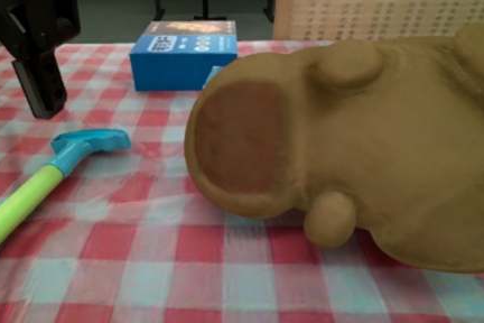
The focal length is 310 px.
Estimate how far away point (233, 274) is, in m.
0.19
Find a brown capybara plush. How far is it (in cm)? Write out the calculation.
Position in the image: (437, 165)
Opposite edges: (345, 40), (345, 241)
Size in pixels = 241 − 40 = 201 px
Real size ≈ 9.7 cm
Depth = focal length × real size ÷ size in pixels = 310 × 9.7 ÷ 201 = 15.0 cm
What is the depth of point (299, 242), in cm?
21.0
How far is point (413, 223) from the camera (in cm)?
15.0
